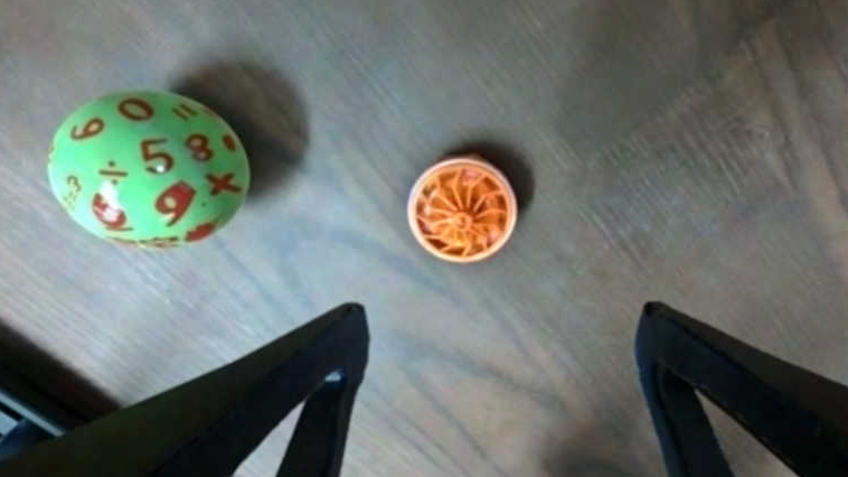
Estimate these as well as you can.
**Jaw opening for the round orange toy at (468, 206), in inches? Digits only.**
2.0

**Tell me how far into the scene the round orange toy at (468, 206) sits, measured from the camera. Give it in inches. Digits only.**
7.5

